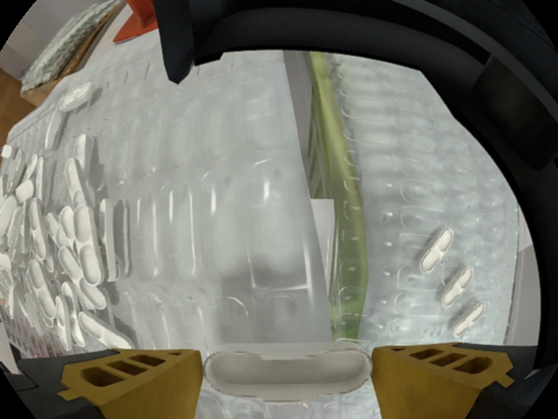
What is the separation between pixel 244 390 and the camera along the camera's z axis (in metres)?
0.070

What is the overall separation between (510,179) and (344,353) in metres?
0.093

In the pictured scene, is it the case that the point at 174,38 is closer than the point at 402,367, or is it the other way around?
the point at 174,38

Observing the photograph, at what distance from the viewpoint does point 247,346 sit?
76 millimetres

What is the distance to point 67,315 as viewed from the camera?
116mm

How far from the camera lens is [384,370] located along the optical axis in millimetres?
61

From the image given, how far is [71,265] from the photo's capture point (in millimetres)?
123

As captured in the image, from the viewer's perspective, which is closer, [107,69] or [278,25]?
[278,25]

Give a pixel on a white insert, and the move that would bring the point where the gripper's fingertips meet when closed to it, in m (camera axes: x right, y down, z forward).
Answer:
[107,238], offset (-0.127, -0.042, 0.051)

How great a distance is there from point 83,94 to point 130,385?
0.288m

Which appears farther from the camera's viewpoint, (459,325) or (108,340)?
(459,325)

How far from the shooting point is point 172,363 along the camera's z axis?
0.051 m

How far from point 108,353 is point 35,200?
0.242 m

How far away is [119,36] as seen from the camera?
25.9 centimetres

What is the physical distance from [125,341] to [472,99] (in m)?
0.204

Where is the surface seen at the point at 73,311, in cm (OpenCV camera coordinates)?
(-18.5, 9.2, 12.2)

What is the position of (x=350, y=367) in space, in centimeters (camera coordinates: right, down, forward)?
(3.1, 6.8, 7.5)

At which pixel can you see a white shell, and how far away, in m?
(306, 381), 0.076 m

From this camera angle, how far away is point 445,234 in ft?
0.718
